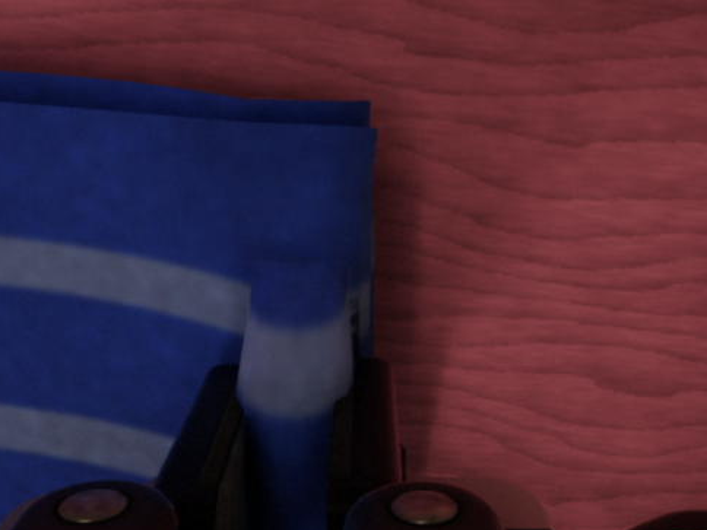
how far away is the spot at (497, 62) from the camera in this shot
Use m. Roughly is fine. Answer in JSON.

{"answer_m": 0.12}

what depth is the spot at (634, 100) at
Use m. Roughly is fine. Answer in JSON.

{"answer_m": 0.12}

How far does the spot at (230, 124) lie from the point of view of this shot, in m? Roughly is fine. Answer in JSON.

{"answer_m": 0.10}

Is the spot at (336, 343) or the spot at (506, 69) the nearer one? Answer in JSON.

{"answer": "spot at (336, 343)"}

